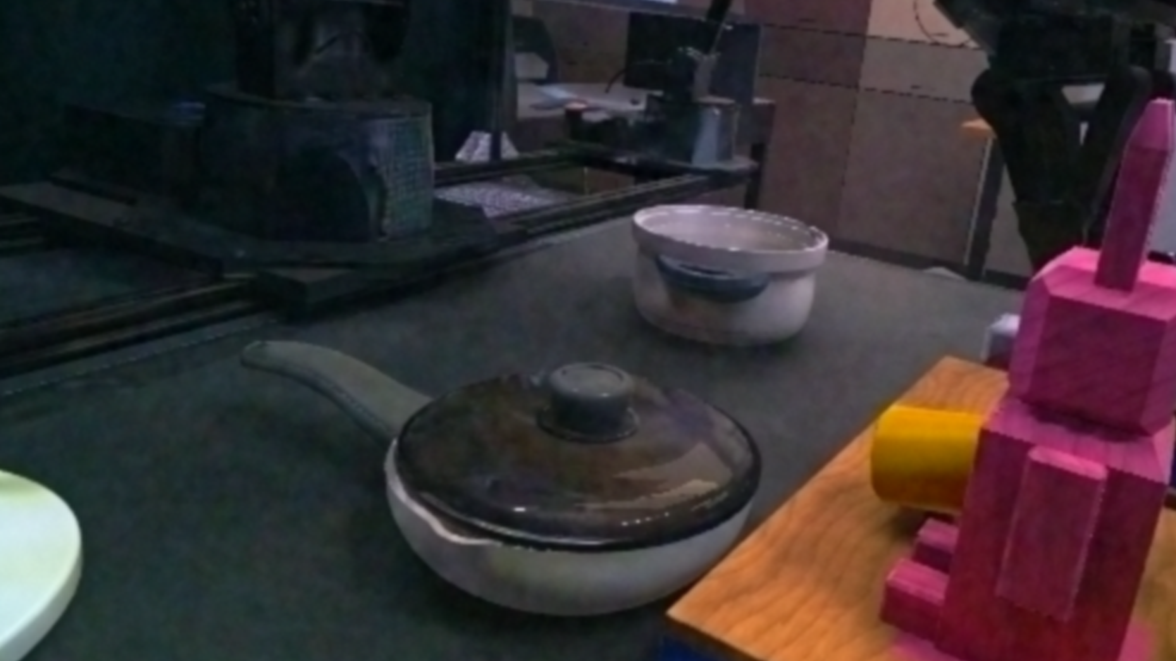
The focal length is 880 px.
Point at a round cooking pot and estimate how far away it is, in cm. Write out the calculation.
Position in the image: (728, 261)
Edge pixels: (634, 265), (815, 285)
Size in pixels = √((815 - 634)² + (285 - 265)²) = 182 px
Actual size ≈ 10.4 cm
Depth = focal length · actual size / size in pixels = 880 · 10.4 / 182 = 50.3 cm
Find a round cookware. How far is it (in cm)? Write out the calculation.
Position in the image: (545, 454)
Edge pixels: (393, 458), (760, 458)
Size in pixels = 760 - 393 = 367 px
Actual size ≈ 11.2 cm
Depth = focal length · actual size / size in pixels = 880 · 11.2 / 367 = 26.9 cm
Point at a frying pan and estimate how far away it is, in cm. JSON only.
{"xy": [549, 583], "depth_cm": 23.3}
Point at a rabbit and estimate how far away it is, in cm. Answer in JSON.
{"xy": [1050, 554], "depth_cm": 16.7}
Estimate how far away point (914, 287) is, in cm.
66.3
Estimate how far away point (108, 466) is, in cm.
30.5
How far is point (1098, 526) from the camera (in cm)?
16.6
